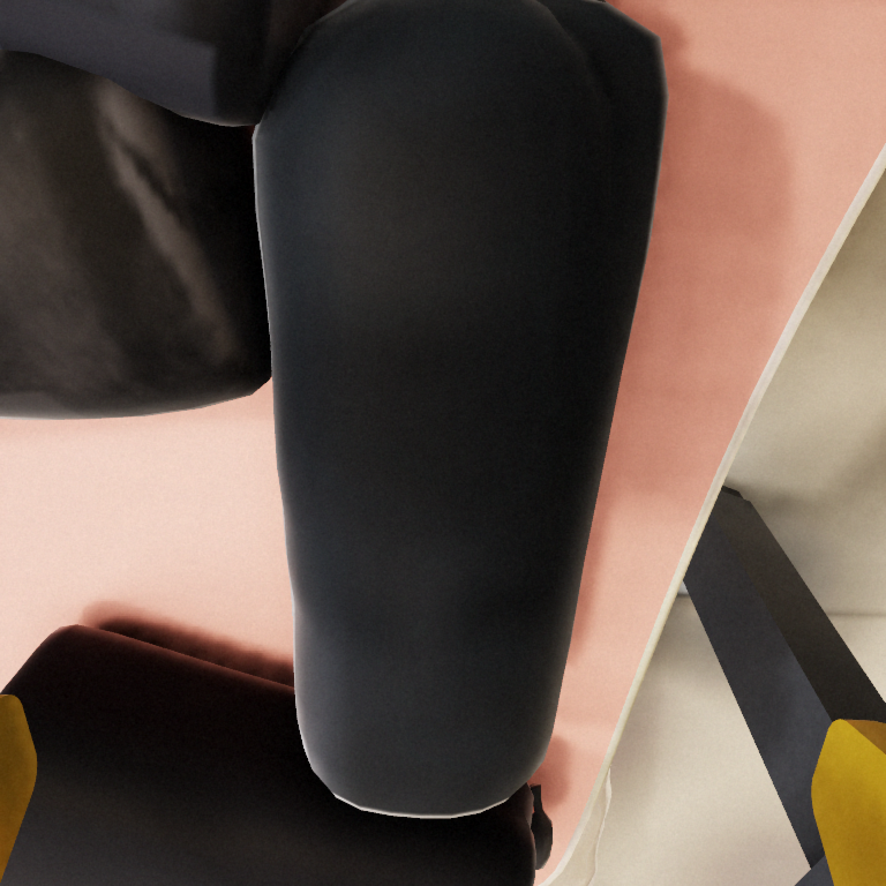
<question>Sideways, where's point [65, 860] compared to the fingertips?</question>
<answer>9.0cm to the left</answer>
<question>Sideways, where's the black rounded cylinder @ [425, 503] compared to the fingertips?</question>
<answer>0.2cm to the left</answer>
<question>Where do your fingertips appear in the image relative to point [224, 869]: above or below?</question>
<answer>above</answer>
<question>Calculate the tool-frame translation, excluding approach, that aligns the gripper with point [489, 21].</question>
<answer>0.8cm to the right; 7.8cm up</answer>
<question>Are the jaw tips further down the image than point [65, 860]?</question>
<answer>no</answer>
